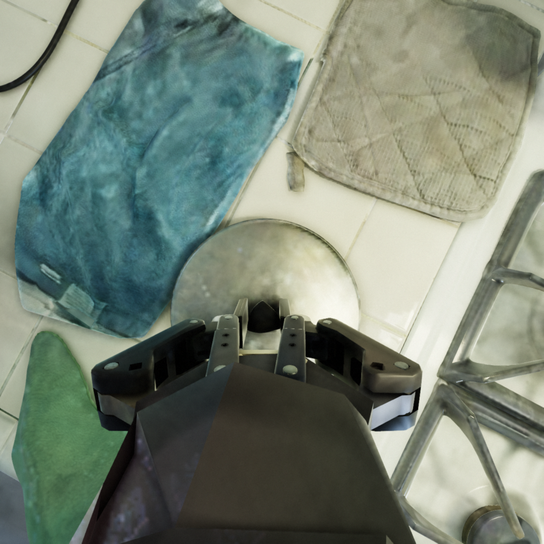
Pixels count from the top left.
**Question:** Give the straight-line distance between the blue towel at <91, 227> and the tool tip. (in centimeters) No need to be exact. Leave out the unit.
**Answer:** 16

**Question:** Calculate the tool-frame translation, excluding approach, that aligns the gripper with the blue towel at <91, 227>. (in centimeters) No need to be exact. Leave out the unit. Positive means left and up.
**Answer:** (14, 6)

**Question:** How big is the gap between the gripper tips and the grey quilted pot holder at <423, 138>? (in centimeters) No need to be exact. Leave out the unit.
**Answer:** 21

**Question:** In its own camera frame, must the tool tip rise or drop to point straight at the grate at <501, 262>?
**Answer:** up

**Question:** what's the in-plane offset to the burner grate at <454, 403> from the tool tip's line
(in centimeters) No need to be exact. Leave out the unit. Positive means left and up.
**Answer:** (-16, -9)

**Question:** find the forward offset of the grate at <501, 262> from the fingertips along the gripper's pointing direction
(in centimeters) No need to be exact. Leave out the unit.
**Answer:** 5

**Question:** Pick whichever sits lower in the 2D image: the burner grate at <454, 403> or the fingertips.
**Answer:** the burner grate at <454, 403>

